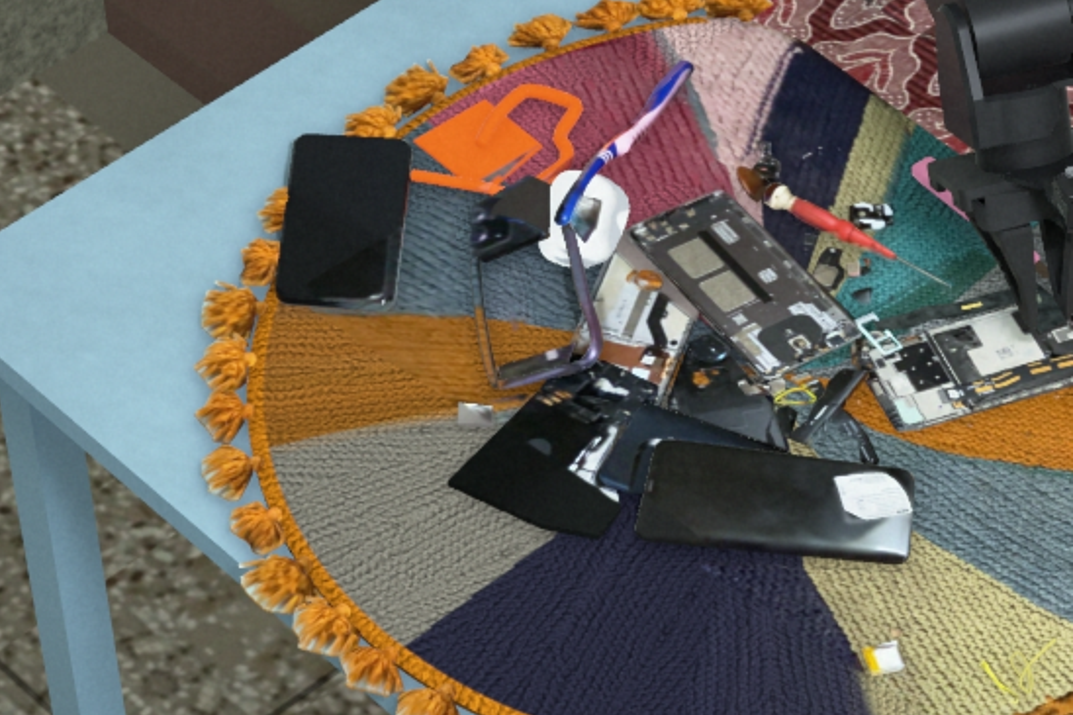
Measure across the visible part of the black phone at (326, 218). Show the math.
Physical size: about 7.6 cm
Edges: (284, 214), (404, 228)
Apparent size = sqrt((404 - 284)^2 + (228 - 214)^2) = 121 px
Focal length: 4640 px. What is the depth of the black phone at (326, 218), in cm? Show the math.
Distance = focal length * physical size / apparent size = 4640 * 7.6 / 121 = 291.4 cm
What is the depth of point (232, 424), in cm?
274.2
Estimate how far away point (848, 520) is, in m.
2.654
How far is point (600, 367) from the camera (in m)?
2.751
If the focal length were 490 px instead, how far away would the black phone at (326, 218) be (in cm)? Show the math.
Distance = focal length * physical size / apparent size = 490 * 7.6 / 121 = 30.8 cm
